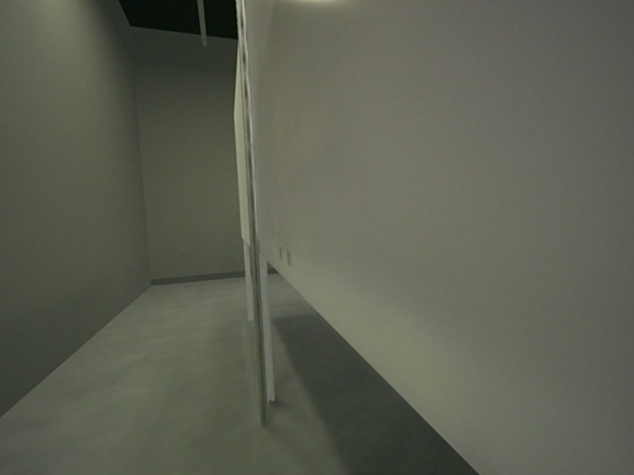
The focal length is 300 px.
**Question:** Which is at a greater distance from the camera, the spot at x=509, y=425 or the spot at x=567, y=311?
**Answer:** the spot at x=509, y=425

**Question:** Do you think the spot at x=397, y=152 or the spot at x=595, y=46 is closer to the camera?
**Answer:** the spot at x=595, y=46

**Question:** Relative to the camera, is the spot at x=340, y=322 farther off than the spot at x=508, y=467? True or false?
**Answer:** true

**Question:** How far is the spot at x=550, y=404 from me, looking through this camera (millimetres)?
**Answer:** ~103 mm

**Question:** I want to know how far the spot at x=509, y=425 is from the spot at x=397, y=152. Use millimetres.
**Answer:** ~144 mm

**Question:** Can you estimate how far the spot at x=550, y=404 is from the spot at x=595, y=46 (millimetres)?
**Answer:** ~111 mm

